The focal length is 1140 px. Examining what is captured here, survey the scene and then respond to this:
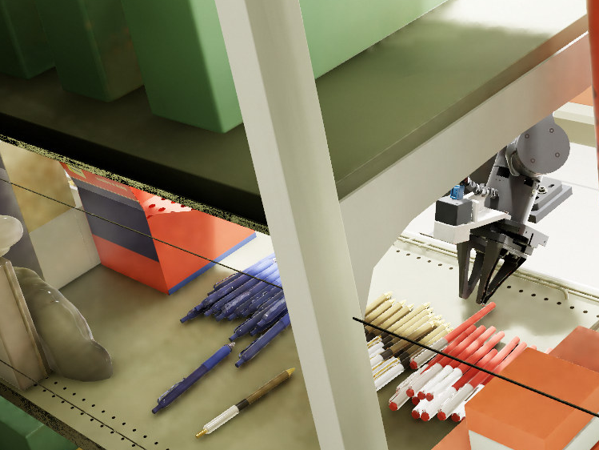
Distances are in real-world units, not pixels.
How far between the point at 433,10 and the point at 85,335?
0.606 metres

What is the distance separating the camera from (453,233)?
1.239 meters

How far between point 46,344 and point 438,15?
651 millimetres

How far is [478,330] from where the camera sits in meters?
1.296

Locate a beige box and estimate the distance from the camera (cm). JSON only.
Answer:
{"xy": [1, 311], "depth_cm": 133.6}

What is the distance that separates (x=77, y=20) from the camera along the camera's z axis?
0.968 m

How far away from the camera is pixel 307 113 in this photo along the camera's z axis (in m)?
0.718

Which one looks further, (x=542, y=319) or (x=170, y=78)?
(x=542, y=319)

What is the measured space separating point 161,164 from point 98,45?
160 mm

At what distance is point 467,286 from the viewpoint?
4.353 ft

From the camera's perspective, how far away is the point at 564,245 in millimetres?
2781

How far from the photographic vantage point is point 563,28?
952mm

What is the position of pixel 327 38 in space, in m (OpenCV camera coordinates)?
(0.023, -0.156, 0.954)

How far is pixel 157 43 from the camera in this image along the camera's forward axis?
898mm

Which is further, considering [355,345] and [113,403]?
[113,403]

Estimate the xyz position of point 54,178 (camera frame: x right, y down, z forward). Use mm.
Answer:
(-331, -62, 1533)

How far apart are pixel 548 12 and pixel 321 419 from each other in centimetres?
41.1

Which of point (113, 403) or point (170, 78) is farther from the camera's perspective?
point (113, 403)
